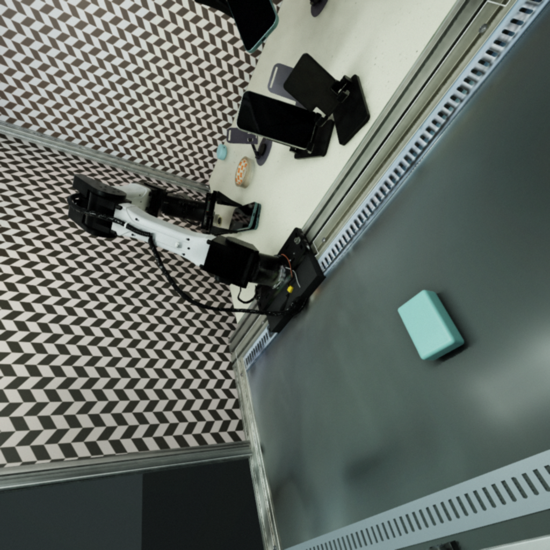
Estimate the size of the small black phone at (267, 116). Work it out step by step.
Physical size ~ 14.6 cm
Edge pixels: (239, 108), (313, 131)
Size in pixels = sqrt((313 - 239)**2 + (131 - 108)**2) = 77 px
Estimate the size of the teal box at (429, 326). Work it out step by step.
Physical size ~ 7.2 cm
Edge pixels: (413, 297), (445, 354)
Size in pixels = sqrt((445 - 413)**2 + (354 - 297)**2) = 65 px
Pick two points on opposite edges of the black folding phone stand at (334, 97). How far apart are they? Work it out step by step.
Physical size ~ 15.0 cm
Edge pixels: (295, 65), (365, 123)
Size in pixels = sqrt((365 - 295)**2 + (123 - 65)**2) = 91 px
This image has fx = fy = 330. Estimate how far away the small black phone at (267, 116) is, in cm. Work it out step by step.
Distance = focal length * physical size / size in pixels = 330 * 14.6 / 77 = 62.6 cm
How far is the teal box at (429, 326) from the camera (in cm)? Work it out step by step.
Distance = focal length * physical size / size in pixels = 330 * 7.2 / 65 = 36.6 cm
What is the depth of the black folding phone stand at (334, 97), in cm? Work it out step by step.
Distance = focal length * physical size / size in pixels = 330 * 15.0 / 91 = 54.4 cm
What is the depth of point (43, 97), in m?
1.023
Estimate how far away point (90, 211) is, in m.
0.611
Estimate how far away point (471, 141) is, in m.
0.394
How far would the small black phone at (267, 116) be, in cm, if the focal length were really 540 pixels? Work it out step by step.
Distance = focal length * physical size / size in pixels = 540 * 14.6 / 77 = 102.4 cm
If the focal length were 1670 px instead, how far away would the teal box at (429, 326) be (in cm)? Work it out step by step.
Distance = focal length * physical size / size in pixels = 1670 * 7.2 / 65 = 185.0 cm
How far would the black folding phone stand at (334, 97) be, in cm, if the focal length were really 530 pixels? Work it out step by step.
Distance = focal length * physical size / size in pixels = 530 * 15.0 / 91 = 87.4 cm
